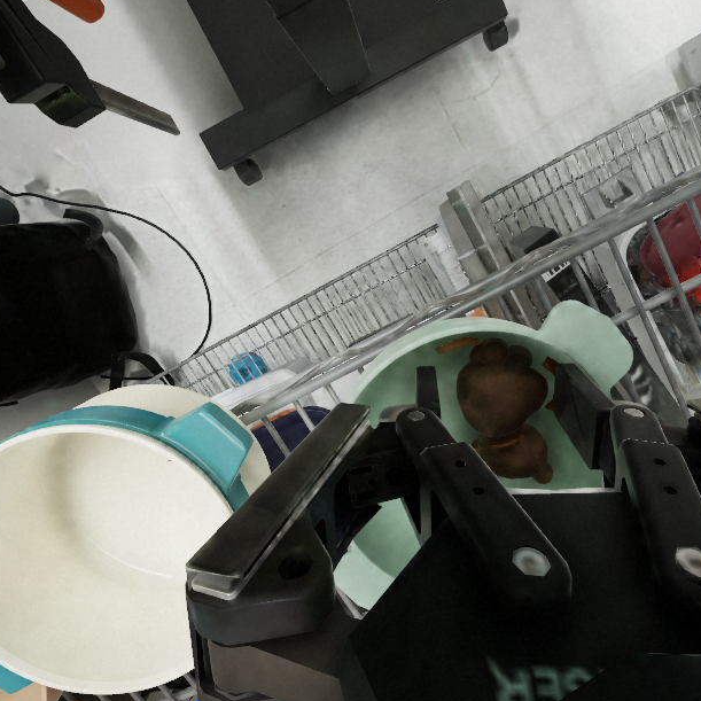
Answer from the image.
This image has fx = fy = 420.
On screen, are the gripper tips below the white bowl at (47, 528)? No.
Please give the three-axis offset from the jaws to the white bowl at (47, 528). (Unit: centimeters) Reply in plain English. 22.0 cm to the left, 9.3 cm down and 2.5 cm forward to reach the white bowl at (47, 528).
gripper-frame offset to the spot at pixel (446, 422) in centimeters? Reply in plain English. 1.4 cm to the left, 3.9 cm down and 3.9 cm forward in the gripper frame.
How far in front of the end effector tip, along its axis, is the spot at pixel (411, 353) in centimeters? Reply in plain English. 3.7 cm from the fingertips.
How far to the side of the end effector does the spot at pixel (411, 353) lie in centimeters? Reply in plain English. About 3.2 cm to the left.
